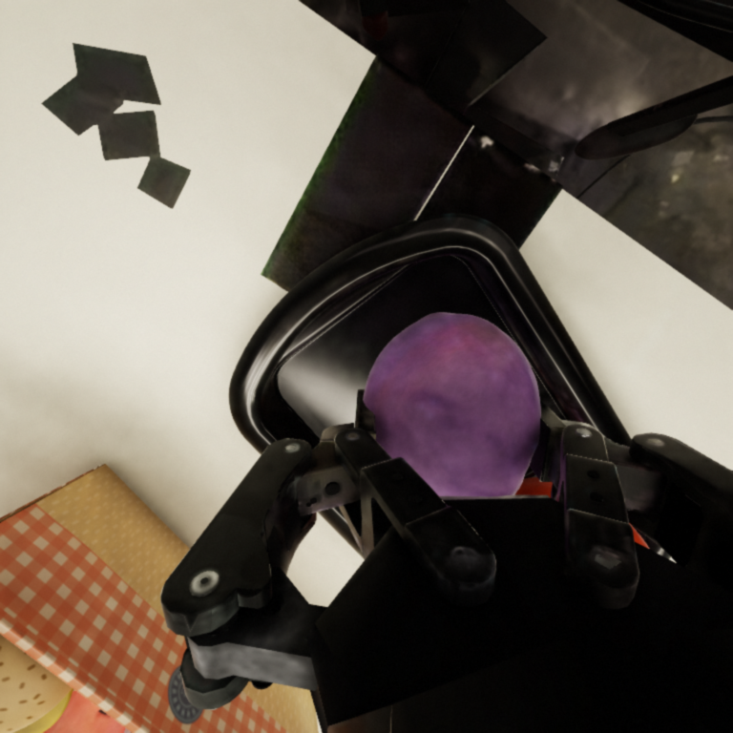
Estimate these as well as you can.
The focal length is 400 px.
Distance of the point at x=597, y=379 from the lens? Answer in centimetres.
About 22 centimetres
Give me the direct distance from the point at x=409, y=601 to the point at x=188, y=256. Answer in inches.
About 7 inches
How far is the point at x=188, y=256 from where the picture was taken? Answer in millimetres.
About 195 millimetres
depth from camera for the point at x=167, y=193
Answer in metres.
About 0.18 metres
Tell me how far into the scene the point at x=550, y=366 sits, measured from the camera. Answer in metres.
About 0.18 metres
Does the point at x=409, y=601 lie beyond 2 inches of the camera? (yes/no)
Yes
